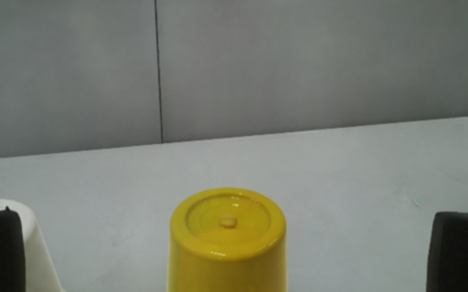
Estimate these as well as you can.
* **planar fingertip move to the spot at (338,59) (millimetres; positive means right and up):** 103, 54
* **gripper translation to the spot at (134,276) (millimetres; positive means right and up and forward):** -58, -81, 160
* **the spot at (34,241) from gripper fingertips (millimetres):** 113
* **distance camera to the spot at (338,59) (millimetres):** 427
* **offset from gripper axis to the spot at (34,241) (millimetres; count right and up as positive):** -78, -27
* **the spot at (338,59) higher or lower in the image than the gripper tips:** higher
